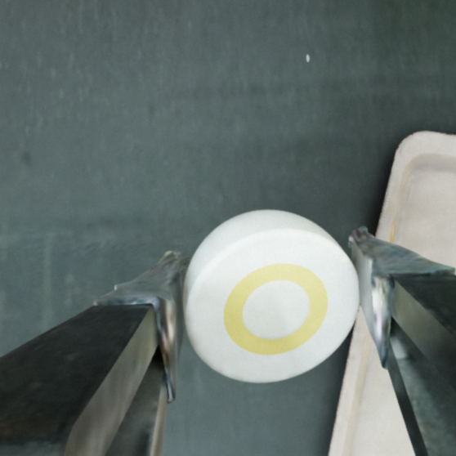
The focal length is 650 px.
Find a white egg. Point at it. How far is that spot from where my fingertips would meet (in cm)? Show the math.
Where the fingertips would meet: pixel (271, 256), depth: about 14.9 cm
White egg: pixel (284, 269), depth: about 13.8 cm
Forward = object depth - fingertip depth = 13.8 - 14.9 = -1.1 cm
Right of the fingertips: about 0.4 cm
Down from the fingertips: about 0.2 cm
Straight-line distance = sqrt(forward^2 + right^2 + down^2) = sqrt((-1.1)^2 + 0.4^2 + 0.2^2) = 1.2 cm
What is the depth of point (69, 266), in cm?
34.1
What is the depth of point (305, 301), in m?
0.142
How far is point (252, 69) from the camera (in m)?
0.374
